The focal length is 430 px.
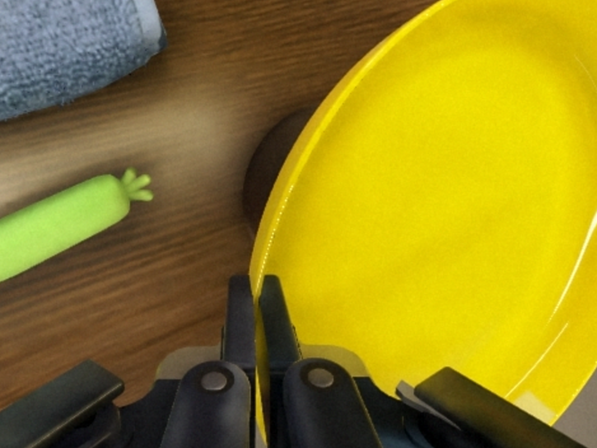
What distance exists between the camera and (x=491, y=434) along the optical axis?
0.07 metres

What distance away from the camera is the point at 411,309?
0.17m

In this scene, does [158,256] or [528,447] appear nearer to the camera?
[528,447]

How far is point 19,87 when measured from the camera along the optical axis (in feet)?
0.41

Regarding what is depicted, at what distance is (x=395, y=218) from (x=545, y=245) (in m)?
0.09

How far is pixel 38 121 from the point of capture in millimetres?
151

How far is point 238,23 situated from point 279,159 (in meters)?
0.06

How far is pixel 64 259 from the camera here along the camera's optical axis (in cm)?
17.6

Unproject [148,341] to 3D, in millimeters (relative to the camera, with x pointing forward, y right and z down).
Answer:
(212, -75, 56)

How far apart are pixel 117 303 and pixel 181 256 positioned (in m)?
0.04

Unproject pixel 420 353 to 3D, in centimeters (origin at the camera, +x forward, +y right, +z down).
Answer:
(17.7, 4.3, 4.6)

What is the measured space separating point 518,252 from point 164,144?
151mm

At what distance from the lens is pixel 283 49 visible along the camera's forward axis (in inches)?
7.75

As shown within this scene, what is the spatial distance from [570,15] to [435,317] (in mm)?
111

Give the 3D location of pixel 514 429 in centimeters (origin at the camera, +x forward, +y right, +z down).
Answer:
(7.1, 2.9, 2.8)

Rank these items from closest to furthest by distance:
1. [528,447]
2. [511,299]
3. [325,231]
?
[528,447] → [325,231] → [511,299]

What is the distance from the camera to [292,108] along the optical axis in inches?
8.29

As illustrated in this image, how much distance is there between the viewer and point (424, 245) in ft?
0.52

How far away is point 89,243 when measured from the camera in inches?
7.05

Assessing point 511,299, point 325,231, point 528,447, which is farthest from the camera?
point 511,299

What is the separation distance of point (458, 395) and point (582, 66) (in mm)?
149

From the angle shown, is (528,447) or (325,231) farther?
(325,231)
